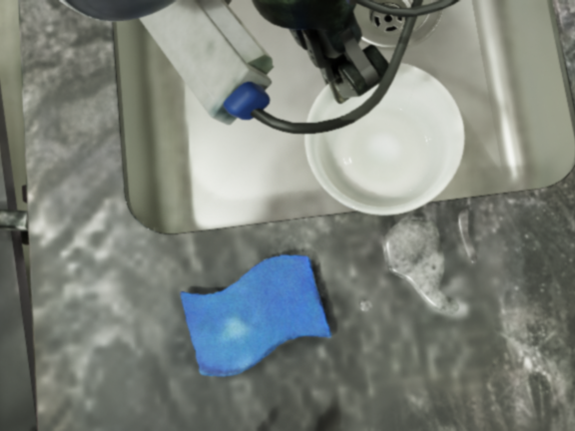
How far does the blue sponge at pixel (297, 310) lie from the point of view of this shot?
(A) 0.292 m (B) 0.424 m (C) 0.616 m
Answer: C
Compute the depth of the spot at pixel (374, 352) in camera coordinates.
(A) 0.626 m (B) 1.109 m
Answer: A
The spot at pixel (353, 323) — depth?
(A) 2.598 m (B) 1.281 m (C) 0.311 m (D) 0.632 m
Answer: D
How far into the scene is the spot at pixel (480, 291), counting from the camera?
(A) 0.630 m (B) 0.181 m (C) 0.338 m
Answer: A
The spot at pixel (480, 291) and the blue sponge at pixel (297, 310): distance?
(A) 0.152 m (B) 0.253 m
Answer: A
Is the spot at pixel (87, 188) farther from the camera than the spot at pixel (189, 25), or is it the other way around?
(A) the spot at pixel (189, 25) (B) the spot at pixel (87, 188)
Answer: B
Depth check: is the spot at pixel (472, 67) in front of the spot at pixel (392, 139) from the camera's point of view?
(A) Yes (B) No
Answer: B
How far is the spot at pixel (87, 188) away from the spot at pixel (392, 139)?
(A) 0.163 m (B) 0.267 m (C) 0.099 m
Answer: B
